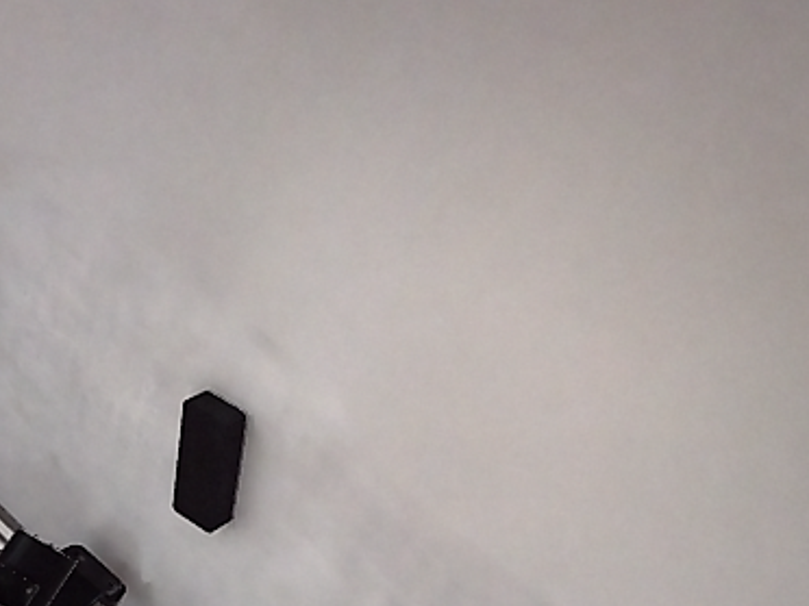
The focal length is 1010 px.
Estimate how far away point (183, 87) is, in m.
0.768
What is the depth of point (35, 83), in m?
0.849
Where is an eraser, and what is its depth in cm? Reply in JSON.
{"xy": [201, 498], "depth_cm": 89.2}
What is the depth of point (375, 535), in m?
0.841
